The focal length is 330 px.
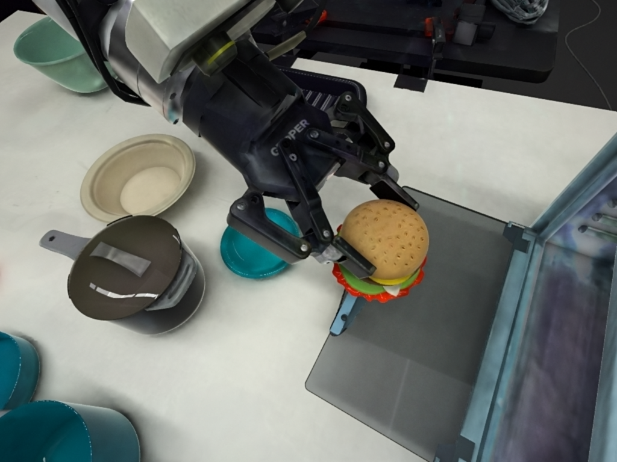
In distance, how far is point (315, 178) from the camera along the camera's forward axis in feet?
0.775

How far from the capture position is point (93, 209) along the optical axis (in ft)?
1.422

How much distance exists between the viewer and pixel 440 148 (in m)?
0.475

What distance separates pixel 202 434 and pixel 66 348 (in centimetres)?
19.3

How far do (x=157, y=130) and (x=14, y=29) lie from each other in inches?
22.58

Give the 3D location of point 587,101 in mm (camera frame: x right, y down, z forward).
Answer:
(1266, -587, 1520)

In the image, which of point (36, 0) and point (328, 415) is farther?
point (328, 415)

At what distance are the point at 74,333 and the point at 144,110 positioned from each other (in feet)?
1.255

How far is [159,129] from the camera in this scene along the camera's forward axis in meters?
0.554

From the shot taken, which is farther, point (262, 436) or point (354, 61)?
point (354, 61)

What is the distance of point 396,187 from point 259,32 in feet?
1.789

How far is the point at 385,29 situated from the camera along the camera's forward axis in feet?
1.943

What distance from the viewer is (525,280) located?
0.329m

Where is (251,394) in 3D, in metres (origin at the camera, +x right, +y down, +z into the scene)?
(-0.058, 0.166, 0.339)

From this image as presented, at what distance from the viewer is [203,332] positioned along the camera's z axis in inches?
14.79

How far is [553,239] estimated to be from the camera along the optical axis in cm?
34.3

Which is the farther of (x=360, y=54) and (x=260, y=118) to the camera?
(x=360, y=54)

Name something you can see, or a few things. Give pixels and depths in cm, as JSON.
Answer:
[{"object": "beige bowl", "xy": [160, 175], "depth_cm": 50.0}, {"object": "dark pot lid", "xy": [117, 266], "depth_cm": 31.9}]
